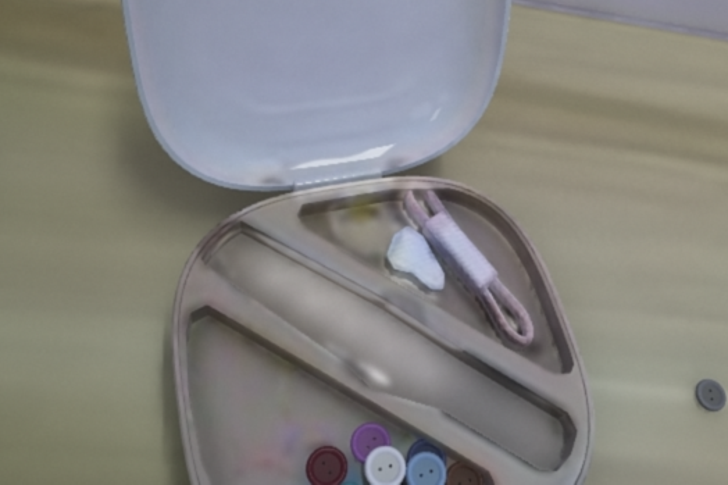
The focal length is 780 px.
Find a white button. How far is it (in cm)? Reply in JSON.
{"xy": [378, 477], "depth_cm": 21.1}
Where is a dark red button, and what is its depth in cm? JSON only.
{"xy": [313, 471], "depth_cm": 21.0}
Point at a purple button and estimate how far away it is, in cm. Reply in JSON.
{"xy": [384, 438], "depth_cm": 21.9}
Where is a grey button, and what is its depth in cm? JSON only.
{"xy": [706, 389], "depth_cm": 28.0}
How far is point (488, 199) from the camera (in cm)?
26.1
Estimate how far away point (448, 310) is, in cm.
24.6
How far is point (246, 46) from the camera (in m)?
0.240
